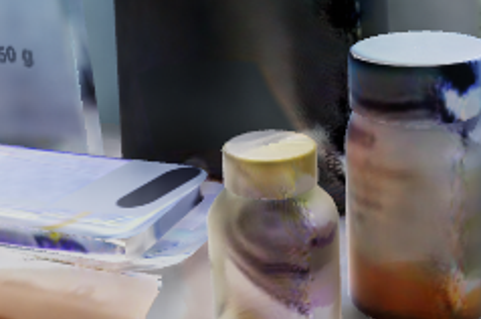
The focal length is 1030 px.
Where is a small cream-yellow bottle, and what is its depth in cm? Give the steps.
Position in the image: (263, 194)
Opposite edges: (208, 254), (339, 249)
Apparent size = sqrt((339 - 208)^2 + (254 - 249)^2) = 131 px
Physical size ≈ 4.7 cm
Depth = focal length * physical size / apparent size = 1030 * 4.7 / 131 = 37.0 cm
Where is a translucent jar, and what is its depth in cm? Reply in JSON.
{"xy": [407, 285], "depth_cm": 38.7}
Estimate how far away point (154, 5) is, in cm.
48.7
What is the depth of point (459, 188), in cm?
37.4
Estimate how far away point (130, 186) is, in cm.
45.5
